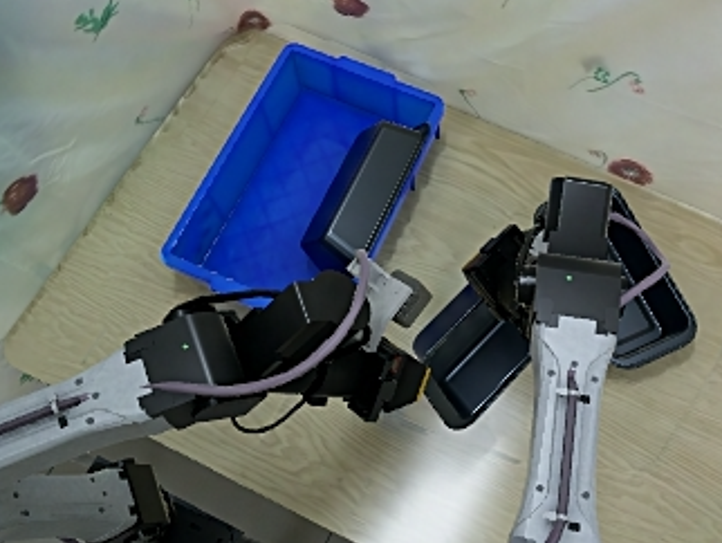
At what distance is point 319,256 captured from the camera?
107.0 centimetres

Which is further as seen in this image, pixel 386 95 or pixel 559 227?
pixel 386 95

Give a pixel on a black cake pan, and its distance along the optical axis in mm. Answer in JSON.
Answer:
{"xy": [389, 171], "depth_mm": 1064}

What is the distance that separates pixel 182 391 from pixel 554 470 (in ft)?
0.908

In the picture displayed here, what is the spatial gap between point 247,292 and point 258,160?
56.2 cm

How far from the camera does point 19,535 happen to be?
0.775 meters

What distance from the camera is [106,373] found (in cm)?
63.6

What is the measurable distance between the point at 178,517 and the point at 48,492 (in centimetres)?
25.8

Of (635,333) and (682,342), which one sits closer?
(682,342)

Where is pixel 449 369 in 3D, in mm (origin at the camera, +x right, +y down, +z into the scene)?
(102, 110, 922)

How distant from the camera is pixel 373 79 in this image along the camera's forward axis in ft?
3.765

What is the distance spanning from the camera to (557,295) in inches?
24.42

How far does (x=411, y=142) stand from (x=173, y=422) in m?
0.557

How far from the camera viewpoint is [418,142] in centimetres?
108.3

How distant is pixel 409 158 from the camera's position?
3.526 ft

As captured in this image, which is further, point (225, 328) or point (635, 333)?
point (635, 333)

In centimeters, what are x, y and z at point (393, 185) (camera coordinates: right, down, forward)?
(4.4, -11.2, 106.1)

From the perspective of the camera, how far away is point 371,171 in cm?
105.9
